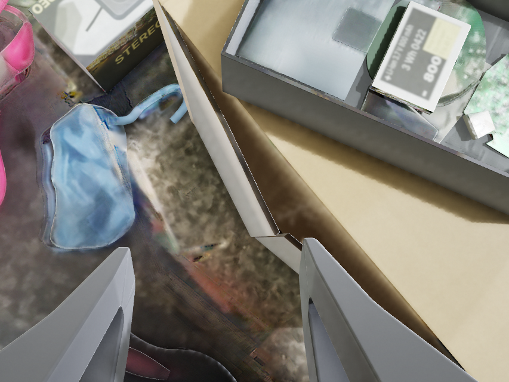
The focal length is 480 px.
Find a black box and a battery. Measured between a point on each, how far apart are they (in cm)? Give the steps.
Black box: pixel (371, 140), depth ≈ 23.4 cm
Battery: pixel (432, 58), depth ≈ 24.1 cm
Difference in the image plane ≈ 5.3 cm
Depth difference = 24.1 − 23.4 = 0.7 cm
Straight-line distance = √(difference in the image plane² + depth difference²) = √(5.3² + 0.7²) = 5.3 cm
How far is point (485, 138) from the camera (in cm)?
24.7
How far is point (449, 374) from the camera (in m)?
0.07
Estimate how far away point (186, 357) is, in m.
0.52
